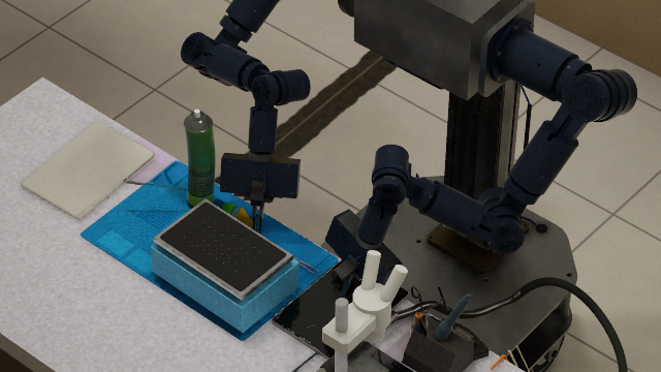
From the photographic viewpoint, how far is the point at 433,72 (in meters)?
4.40

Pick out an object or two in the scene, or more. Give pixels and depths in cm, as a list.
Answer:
- white grey stand (347, 331): 397.7 cm
- green cylindrical container (203, 187): 455.2 cm
- off-white rectangular slab (102, 168): 468.8 cm
- blue heating machine (223, 262): 433.8 cm

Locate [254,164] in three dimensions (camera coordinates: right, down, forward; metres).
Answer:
(-0.156, -0.043, 4.463)

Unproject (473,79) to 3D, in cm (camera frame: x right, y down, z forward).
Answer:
(28.6, -21.4, 435.5)

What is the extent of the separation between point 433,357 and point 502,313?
2.342 feet

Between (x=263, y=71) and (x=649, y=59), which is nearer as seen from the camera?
(x=263, y=71)

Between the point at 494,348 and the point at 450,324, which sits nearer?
the point at 450,324

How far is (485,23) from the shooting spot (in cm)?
428.3

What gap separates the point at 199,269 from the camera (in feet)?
14.21

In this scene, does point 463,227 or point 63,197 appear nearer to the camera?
point 463,227

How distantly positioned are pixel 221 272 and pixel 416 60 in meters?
0.58

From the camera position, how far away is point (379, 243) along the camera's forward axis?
166.80 inches

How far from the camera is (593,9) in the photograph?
615.0 centimetres

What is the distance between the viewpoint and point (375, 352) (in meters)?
4.30

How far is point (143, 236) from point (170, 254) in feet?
0.58

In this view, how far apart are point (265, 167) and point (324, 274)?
0.819ft

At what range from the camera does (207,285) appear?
433.5cm

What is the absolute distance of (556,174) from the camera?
4237mm
